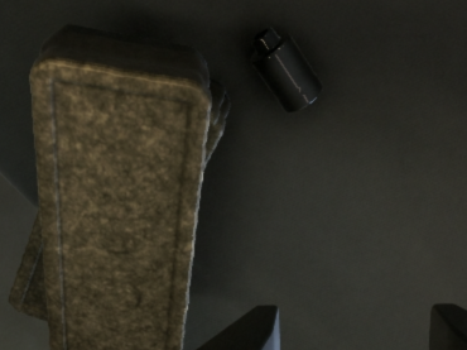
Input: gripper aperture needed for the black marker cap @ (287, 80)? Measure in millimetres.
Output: 17 millimetres
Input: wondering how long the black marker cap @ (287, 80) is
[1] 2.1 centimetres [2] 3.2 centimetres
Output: 2
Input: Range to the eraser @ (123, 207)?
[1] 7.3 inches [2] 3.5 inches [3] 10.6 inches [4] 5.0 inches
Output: 1
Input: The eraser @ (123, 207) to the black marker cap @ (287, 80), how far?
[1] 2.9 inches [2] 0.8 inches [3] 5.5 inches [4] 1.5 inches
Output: 1
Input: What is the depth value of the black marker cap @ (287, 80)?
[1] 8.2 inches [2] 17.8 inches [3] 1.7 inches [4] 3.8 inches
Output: 1
